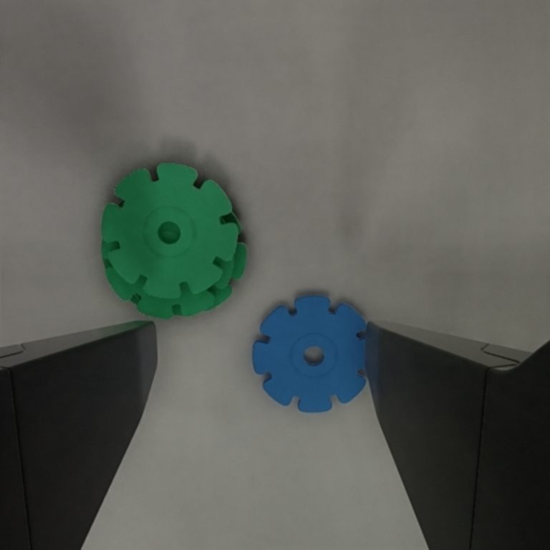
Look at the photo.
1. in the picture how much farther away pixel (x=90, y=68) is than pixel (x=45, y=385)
roughly 0.057 metres
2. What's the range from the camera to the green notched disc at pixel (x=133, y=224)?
roughly 0.122 metres
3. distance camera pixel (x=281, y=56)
roughly 0.121 metres
